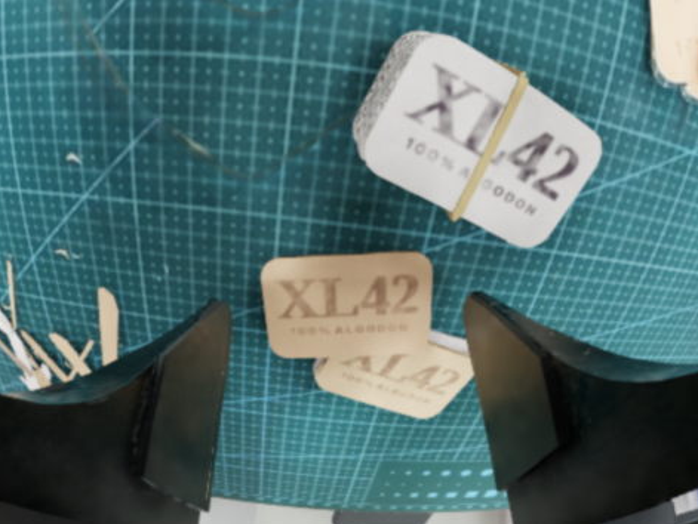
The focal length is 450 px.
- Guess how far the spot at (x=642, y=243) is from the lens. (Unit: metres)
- Around 0.155 meters.
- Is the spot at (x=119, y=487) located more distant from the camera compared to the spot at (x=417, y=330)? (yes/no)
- No.
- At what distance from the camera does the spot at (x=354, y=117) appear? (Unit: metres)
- Around 0.129 meters.
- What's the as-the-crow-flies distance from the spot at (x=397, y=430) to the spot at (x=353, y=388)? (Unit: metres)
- Around 0.043 meters.
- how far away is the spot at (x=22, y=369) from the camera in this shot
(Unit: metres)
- Around 0.178 meters.
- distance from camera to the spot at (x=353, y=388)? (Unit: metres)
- Around 0.182 meters.
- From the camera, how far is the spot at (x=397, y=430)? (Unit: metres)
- Around 0.205 meters.
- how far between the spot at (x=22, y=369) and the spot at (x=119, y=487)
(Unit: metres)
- Around 0.158 meters.
